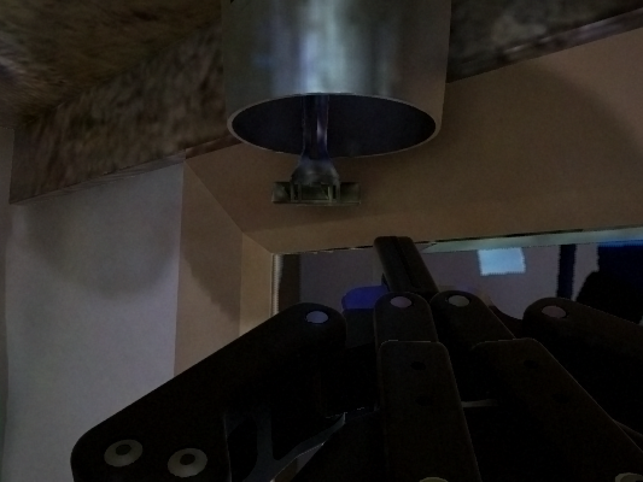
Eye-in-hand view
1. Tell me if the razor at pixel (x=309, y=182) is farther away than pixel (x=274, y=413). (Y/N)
Y
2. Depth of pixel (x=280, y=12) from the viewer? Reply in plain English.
The depth of pixel (x=280, y=12) is 18.7 cm.
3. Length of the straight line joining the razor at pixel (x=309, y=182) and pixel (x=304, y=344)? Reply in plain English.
The estimated distance from pixel (x=304, y=344) to the razor at pixel (x=309, y=182) is 15.2 cm.
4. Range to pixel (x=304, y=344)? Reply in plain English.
The distance from the camera to pixel (x=304, y=344) comes out to 11.2 cm.
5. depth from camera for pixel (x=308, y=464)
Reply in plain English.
The distance between the lens and pixel (x=308, y=464) is 8.9 cm.
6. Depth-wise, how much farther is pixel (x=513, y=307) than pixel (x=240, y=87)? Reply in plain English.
With pixel (x=240, y=87) set to zero depth, pixel (x=513, y=307) sits at 3.0 cm.
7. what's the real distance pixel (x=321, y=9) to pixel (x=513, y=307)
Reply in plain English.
The actual distance between pixel (x=321, y=9) and pixel (x=513, y=307) is close to 13.0 cm.
